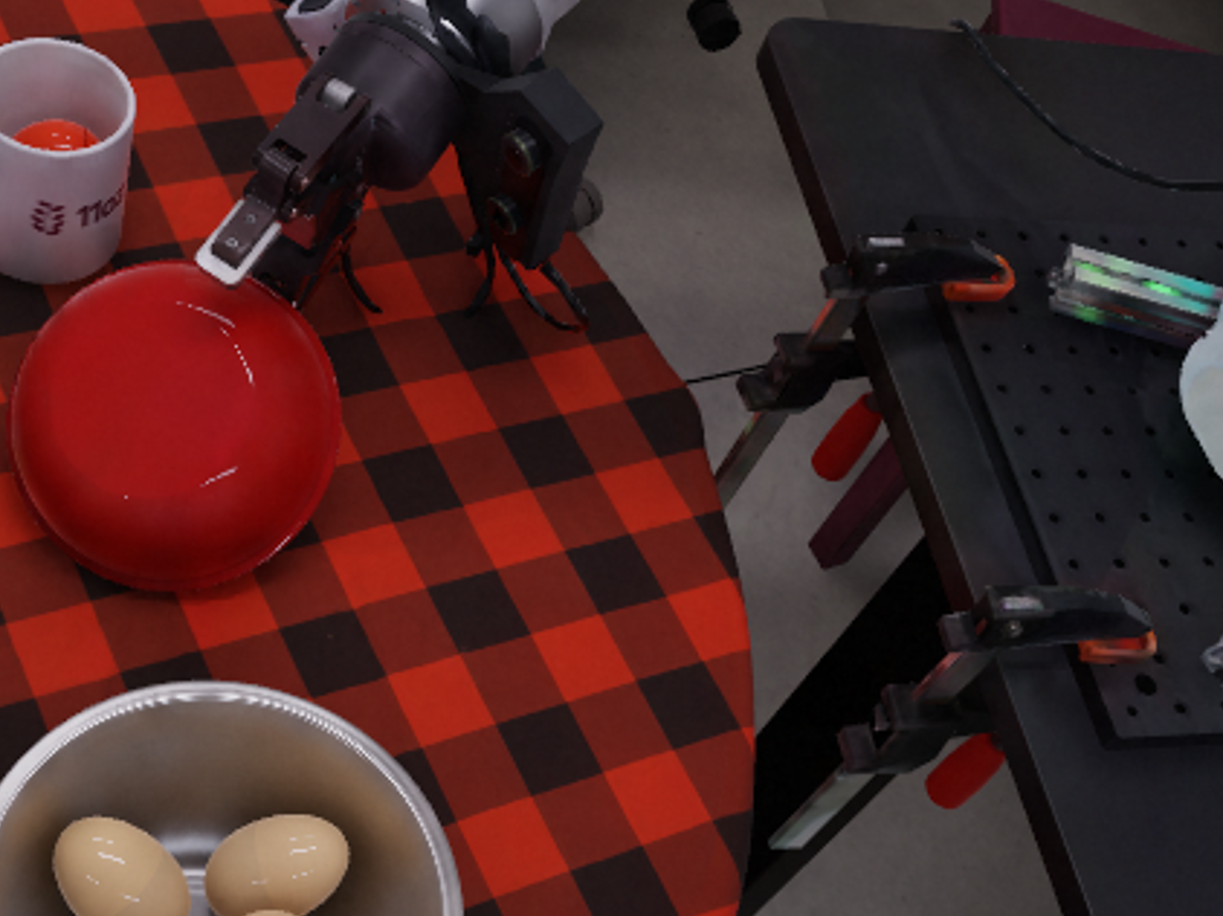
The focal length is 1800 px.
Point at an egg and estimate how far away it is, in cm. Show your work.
Pixel: (265, 868)
Edge pixels: (203, 876), (347, 858)
Size in pixels = sqrt((347 - 203)^2 + (876 - 858)^2) = 145 px
True size ≈ 6.2 cm
Distance from the camera = focal length * true size / size in pixels = 1800 * 6.2 / 145 = 77.0 cm
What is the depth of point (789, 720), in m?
1.137
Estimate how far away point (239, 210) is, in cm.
78.6
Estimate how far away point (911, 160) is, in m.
0.984
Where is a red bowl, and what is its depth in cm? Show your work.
Pixel: (149, 404)
Edge pixels: (55, 543), (292, 306)
Size in pixels = sqrt((292 - 55)^2 + (543 - 306)^2) = 335 px
True size ≈ 15.9 cm
Distance from the camera = focal length * true size / size in pixels = 1800 * 15.9 / 335 = 85.4 cm
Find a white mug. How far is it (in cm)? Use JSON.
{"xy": [44, 79], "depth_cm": 92.9}
